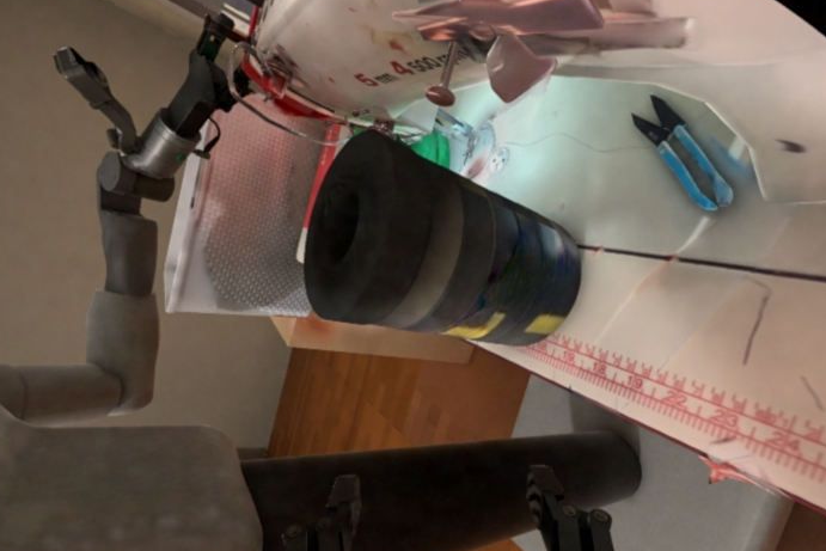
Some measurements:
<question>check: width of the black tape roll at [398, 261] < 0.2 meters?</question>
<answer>Yes</answer>
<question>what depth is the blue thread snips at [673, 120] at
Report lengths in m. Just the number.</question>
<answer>0.252</answer>
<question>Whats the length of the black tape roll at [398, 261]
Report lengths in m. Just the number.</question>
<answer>0.197</answer>
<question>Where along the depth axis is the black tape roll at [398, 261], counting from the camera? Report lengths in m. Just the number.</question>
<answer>0.192</answer>
